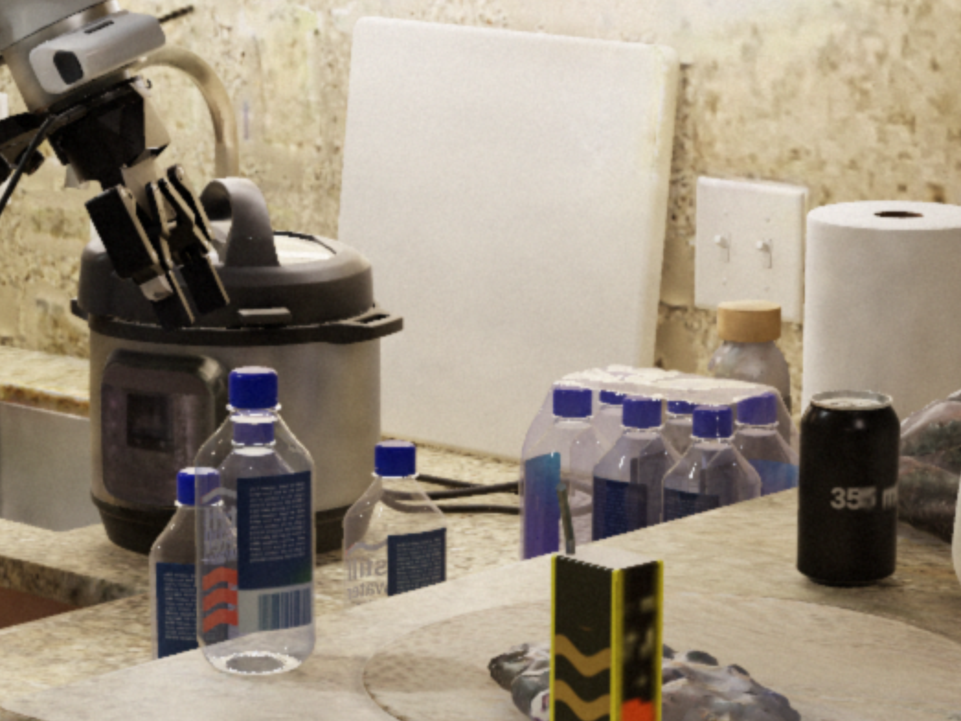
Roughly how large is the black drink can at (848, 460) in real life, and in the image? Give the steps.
Actual size: about 13.4 cm
Endpoints: (845, 588), (851, 390)
Apparent size = sqrt((851 - 845)^2 + (588 - 390)^2) = 198 px
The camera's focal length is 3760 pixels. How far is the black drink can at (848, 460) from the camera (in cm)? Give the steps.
Depth = focal length * actual size / apparent size = 3760 * 13.4 / 198 = 254.5 cm
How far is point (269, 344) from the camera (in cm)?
294.8
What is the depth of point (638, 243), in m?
3.267
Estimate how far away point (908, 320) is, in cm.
292.2
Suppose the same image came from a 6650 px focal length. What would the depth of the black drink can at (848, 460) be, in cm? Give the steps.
Depth = focal length * actual size / apparent size = 6650 * 13.4 / 198 = 450.1 cm
